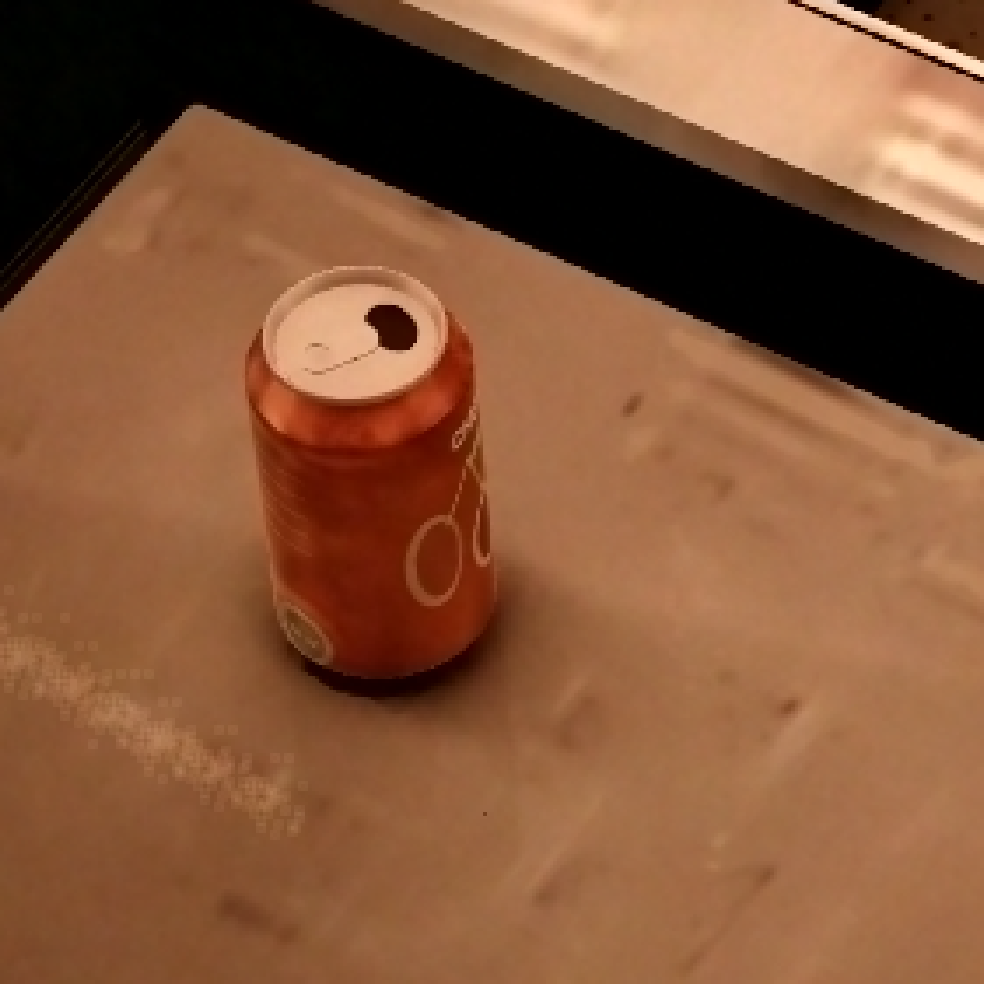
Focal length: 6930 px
### Check whether the width of the red soda can is under 0.03 meters. Reply YES or NO.
NO.

### Looking at this photo, what's the depth of the red soda can?
It's roughly 2.0 meters from the lens.

